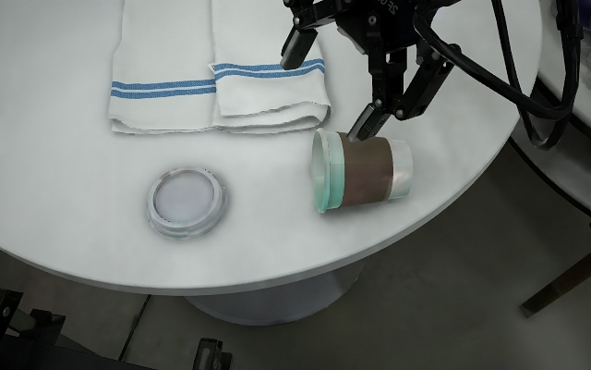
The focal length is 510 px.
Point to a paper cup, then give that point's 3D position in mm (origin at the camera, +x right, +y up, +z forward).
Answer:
[360, 178], at (64, 7, 497)

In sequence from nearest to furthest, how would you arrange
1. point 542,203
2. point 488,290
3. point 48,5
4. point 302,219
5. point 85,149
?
point 302,219, point 85,149, point 48,5, point 488,290, point 542,203

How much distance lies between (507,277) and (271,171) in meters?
0.934

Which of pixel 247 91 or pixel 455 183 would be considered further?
pixel 247 91

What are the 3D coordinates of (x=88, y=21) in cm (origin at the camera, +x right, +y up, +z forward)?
(-29.4, 23.1, 71.9)

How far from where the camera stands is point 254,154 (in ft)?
1.946

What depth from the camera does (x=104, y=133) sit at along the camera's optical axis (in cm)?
61.7

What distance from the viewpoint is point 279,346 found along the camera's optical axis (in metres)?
1.218

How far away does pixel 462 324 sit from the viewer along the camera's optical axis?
48.34 inches

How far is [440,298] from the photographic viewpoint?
1262mm

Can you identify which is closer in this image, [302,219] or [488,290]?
[302,219]

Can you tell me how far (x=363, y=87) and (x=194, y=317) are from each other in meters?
0.840

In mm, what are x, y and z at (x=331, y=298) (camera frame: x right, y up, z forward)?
(88, -279, 1252)

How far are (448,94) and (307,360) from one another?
2.598 feet

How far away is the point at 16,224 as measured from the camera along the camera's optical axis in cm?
55.8

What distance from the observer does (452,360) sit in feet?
3.892

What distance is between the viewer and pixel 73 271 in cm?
52.7

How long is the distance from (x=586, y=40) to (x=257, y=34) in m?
0.635
